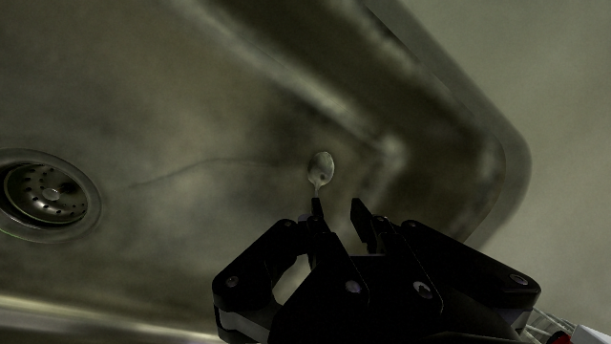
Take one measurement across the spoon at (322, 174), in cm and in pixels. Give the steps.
True size ≈ 3.5 cm
Edges: (307, 174), (333, 174)
Size in the image = 333 - 307 = 26 px
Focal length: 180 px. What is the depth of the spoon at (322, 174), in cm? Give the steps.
Depth = focal length * true size / size in the image = 180 * 3.5 / 26 = 24.2 cm
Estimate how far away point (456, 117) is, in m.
0.126
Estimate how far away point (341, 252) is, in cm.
8.4
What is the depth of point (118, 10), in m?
0.167
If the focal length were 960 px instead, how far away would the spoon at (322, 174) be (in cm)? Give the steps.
Depth = focal length * true size / size in the image = 960 * 3.5 / 26 = 129.2 cm
